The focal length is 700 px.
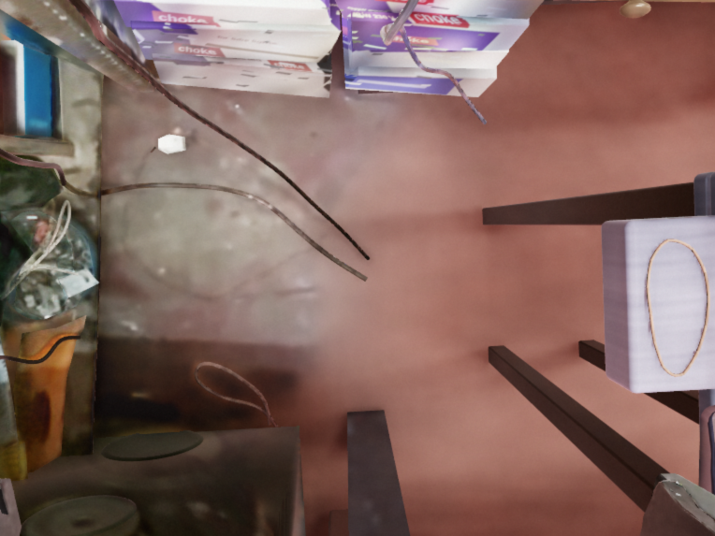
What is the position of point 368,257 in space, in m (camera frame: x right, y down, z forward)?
(0.016, -0.015, 1.035)

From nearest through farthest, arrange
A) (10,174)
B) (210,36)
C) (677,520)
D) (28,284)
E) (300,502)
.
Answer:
1. (677,520)
2. (210,36)
3. (10,174)
4. (28,284)
5. (300,502)

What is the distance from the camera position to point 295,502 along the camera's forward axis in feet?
3.017

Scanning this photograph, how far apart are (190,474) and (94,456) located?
6.94 inches

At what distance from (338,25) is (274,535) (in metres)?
0.521

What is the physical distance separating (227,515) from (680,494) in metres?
0.708

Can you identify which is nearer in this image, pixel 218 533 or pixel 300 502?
pixel 218 533

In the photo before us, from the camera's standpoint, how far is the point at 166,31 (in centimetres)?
74.9

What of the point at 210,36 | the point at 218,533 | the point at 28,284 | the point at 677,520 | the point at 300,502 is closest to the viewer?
the point at 677,520

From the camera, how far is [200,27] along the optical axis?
0.736 m

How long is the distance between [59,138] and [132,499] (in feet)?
1.514

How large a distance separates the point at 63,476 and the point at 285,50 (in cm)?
59.3

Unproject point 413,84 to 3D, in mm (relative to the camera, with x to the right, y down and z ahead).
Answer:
(73, -239, 911)

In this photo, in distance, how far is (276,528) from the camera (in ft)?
2.316

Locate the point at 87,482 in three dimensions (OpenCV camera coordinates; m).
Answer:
(-0.330, 0.262, 0.854)

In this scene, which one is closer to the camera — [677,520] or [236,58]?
[677,520]

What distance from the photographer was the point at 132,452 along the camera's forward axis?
3.147 ft

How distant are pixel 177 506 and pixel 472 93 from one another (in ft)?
2.115

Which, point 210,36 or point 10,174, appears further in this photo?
point 10,174

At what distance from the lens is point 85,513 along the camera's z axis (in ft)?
2.462

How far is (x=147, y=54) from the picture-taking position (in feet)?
2.796

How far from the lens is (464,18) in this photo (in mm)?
677

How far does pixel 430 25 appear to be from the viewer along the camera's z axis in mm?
684
